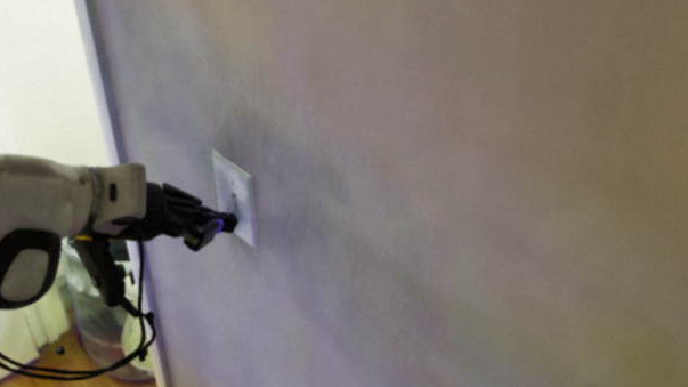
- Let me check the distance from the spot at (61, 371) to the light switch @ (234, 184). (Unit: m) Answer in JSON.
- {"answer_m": 0.319}
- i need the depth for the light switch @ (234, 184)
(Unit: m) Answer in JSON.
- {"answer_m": 1.071}
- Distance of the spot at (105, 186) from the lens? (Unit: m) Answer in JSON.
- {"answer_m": 0.933}
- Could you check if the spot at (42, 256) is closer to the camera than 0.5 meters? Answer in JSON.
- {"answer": false}
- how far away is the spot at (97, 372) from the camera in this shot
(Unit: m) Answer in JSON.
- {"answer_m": 1.007}
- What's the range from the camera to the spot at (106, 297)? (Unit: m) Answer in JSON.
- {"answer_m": 0.967}
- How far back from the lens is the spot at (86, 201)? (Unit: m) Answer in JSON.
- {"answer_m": 0.920}
